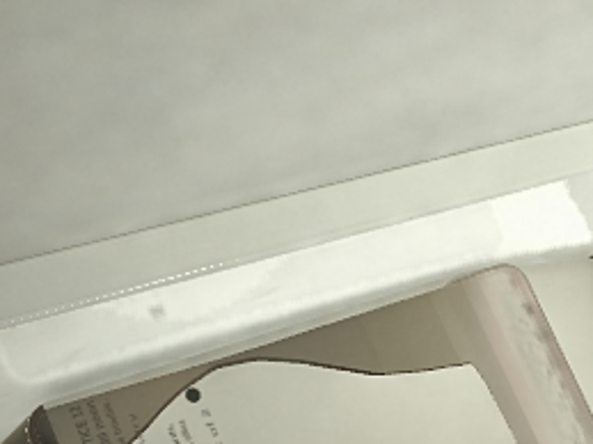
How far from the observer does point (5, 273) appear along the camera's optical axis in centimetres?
52.9

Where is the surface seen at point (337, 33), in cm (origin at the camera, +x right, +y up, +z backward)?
(1.0, 4.7, -47.1)

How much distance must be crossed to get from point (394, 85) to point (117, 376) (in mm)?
161

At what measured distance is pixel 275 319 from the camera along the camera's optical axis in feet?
2.14

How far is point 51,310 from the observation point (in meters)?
0.53

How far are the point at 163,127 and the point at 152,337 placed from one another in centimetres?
13.5

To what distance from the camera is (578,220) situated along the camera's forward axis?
71.4 cm

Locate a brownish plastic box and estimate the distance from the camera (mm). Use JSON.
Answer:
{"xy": [536, 403], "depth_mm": 692}

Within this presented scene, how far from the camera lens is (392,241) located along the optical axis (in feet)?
2.03

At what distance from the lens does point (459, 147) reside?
2.027ft

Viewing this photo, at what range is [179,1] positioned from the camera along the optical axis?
16.23 inches

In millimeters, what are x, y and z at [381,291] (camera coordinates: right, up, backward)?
(30, -25, -683)

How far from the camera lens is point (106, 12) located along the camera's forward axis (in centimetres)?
40.2
